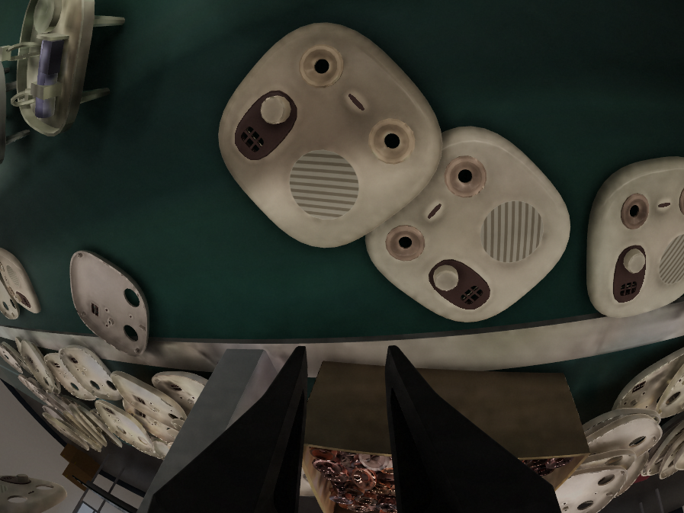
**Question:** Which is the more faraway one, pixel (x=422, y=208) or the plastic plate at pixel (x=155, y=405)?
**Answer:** plastic plate at pixel (x=155, y=405)

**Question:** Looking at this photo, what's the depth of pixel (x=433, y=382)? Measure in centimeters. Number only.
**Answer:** 22

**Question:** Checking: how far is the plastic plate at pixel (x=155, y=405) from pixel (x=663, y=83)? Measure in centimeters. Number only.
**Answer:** 54

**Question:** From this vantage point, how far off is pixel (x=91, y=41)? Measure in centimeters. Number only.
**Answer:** 15

